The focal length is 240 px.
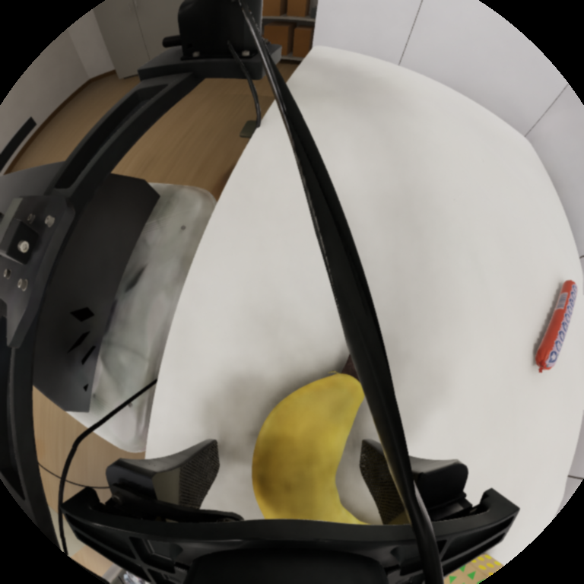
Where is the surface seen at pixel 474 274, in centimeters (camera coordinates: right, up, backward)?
(16.6, 1.6, -17.3)

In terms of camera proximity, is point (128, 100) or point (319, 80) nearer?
point (128, 100)

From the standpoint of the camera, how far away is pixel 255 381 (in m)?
0.142

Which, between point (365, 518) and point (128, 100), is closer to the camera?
point (365, 518)

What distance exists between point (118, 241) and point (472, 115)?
2.232 feet

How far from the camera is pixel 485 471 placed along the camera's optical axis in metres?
0.122

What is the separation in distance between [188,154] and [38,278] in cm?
137.8

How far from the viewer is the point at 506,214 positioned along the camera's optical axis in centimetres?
20.2

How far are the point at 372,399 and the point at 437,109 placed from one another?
1.479 feet

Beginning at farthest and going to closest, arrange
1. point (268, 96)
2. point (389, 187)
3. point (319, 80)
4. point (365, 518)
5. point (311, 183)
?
point (268, 96), point (319, 80), point (389, 187), point (365, 518), point (311, 183)

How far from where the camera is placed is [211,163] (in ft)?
3.677

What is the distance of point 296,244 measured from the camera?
0.556 ft

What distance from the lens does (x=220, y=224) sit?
17.1 cm

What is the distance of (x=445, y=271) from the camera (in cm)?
17.1

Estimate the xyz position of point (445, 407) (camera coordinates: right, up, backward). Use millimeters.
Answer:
(116, -88, -140)

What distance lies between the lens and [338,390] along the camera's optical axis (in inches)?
4.55

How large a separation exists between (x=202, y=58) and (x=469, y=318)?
39.0 centimetres
